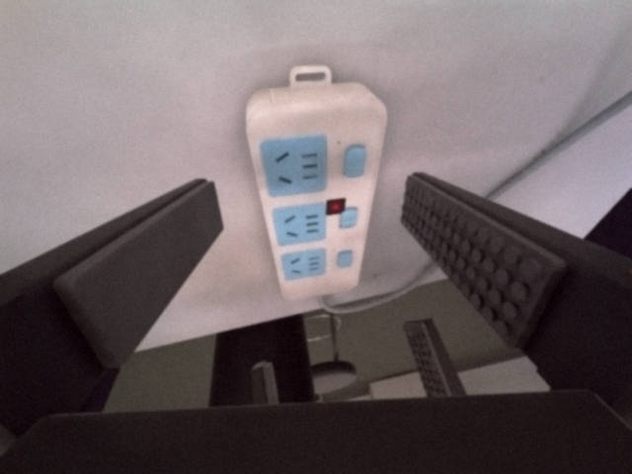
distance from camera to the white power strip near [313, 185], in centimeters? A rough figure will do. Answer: 14 centimeters
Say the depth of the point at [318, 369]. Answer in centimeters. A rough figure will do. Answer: 112 centimeters
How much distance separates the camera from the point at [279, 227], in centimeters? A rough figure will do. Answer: 16 centimeters
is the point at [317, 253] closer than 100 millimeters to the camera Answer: no
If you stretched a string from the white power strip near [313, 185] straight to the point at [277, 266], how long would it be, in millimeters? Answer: 75 millimeters
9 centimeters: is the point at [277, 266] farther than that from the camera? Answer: yes
